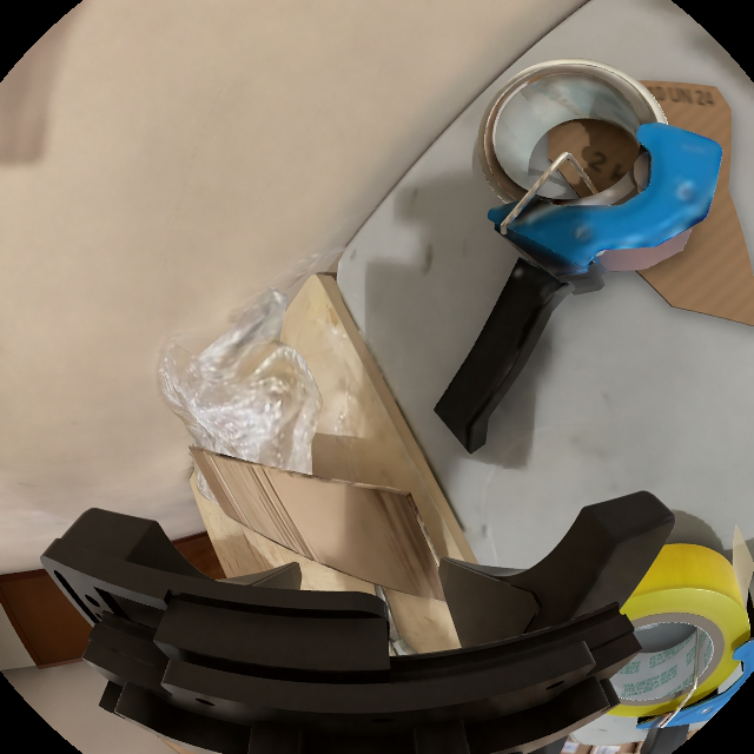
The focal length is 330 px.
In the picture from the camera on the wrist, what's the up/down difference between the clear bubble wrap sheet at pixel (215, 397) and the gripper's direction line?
1.3 cm up
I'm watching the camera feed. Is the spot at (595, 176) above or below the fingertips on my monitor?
above
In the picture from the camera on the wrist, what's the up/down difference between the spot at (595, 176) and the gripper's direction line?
20.1 cm up
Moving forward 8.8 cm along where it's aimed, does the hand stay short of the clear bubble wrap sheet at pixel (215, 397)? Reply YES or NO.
YES
